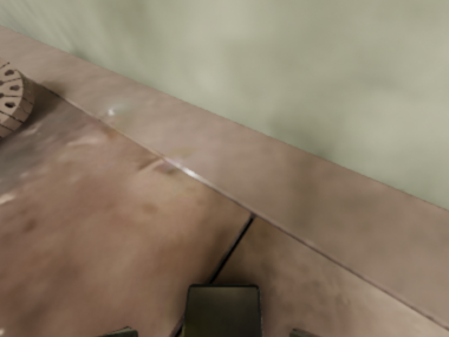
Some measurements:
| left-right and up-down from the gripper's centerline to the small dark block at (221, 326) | 0.4cm right and 1.3cm down |
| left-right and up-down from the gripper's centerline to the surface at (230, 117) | 0.5cm right and 12.7cm up |
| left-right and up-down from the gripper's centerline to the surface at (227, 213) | 0.4cm right and 2.9cm up |
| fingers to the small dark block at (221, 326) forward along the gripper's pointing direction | 1.1cm |
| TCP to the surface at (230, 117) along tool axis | 16.8cm |
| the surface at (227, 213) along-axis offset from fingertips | 7.7cm |
